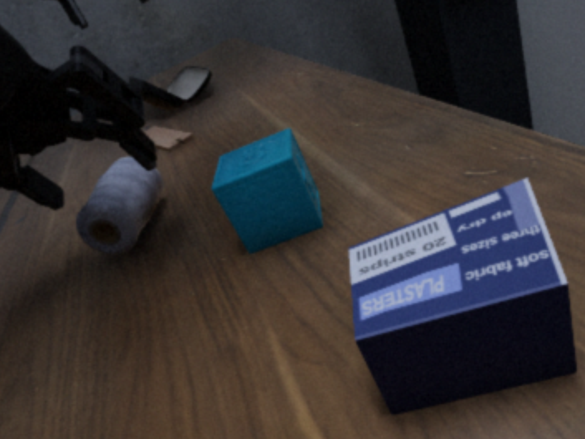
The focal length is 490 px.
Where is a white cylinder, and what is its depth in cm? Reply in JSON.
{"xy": [111, 211], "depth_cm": 39.4}
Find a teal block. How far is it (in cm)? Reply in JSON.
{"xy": [269, 214], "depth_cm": 32.2}
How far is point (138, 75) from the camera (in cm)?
116.3
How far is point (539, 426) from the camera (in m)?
0.173
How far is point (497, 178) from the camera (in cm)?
30.4
